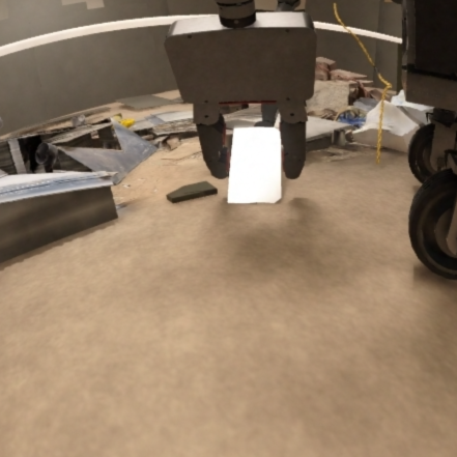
need width of the thin flat plate near x=255, y=155 -> 9.7 centimetres
I want to know how far the thin flat plate near x=255, y=155 is from the camera. -> 63.5 centimetres
